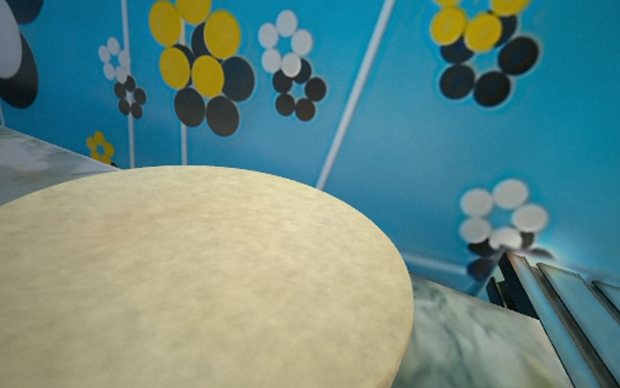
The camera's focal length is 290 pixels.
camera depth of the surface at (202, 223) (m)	0.077
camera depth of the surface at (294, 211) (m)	0.093
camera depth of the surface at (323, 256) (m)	0.073
